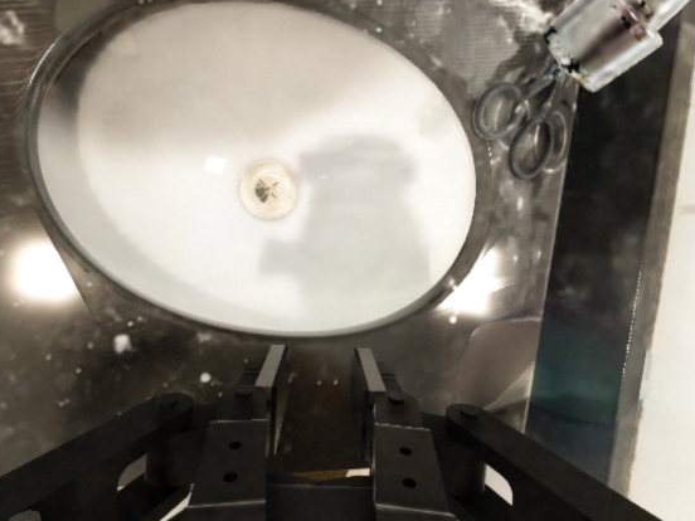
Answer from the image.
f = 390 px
distance camera to the sink drain fitting near [277, 204]: 38.7 cm
farther of the scissors near [550, 82] and the chrome tap near [587, 53]: The scissors
more distant: the spot at [223, 37] or the spot at [535, 365]: The spot at [535, 365]
closer to viewer the spot at [384, 183] vs the spot at [437, 342]: The spot at [437, 342]
